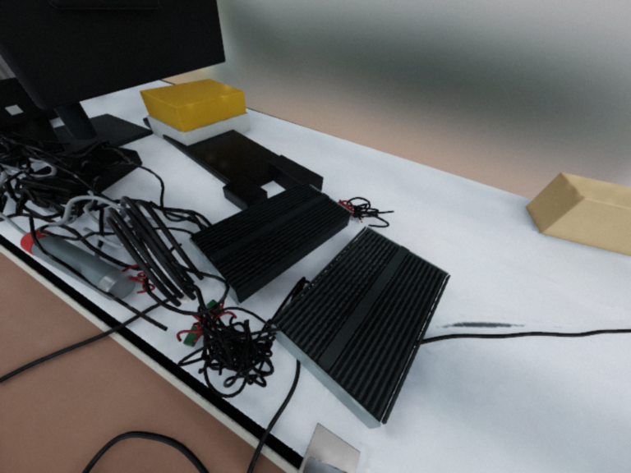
What's the actual width across the yellow box at x=223, y=103? (Unit: inches) Use a full sentence. Answer: The physical width of the yellow box at x=223, y=103 comes out to 9.7 inches.
Quick one: the cardboard box at x=573, y=212 or the computer at x=356, y=316, which is farther out from the camera? Use a full sentence. Answer: In this photo, of the computer at x=356, y=316 and the cardboard box at x=573, y=212, the more distant one is the cardboard box.
What's the as-the-crow-flies distance from the cardboard box at x=573, y=212 to the black cord at x=71, y=347? (Unit: inches) Use a full sentence. Answer: Measured in 3D, the distance from the cardboard box at x=573, y=212 to the black cord at x=71, y=347 is 32.4 inches.
